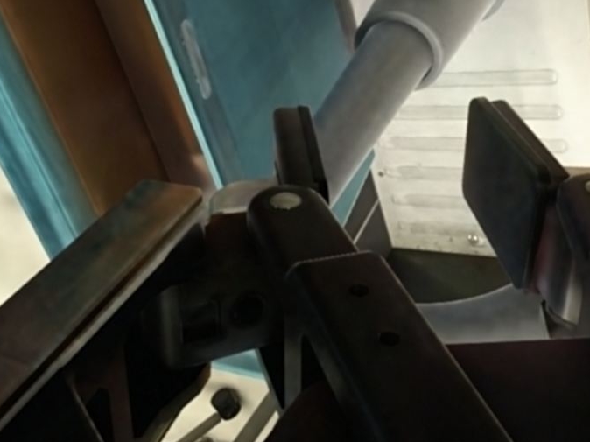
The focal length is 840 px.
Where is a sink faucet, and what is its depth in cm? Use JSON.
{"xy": [410, 57], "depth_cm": 29.0}
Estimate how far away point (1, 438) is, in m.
0.081
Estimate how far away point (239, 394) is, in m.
1.753
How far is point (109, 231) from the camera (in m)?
0.110
